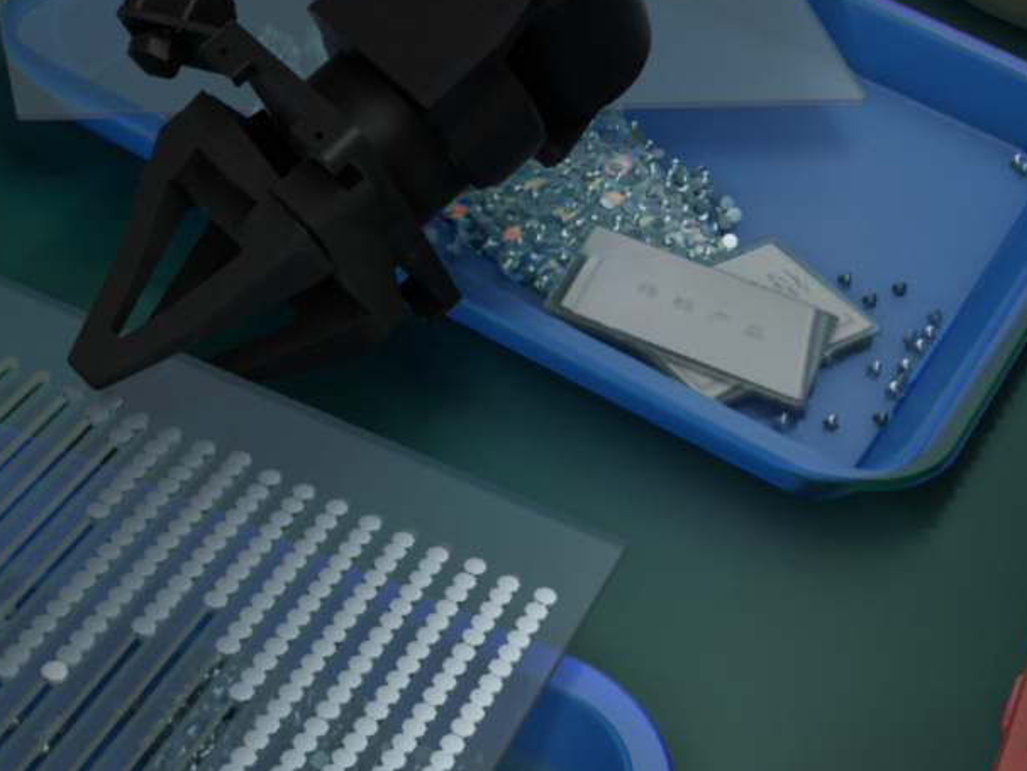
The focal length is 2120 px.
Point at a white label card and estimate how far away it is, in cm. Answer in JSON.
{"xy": [648, 312], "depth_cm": 77.4}
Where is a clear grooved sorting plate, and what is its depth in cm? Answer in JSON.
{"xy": [366, 617], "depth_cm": 56.7}
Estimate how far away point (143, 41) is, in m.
0.669
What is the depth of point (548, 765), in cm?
61.5
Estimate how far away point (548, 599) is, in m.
0.584
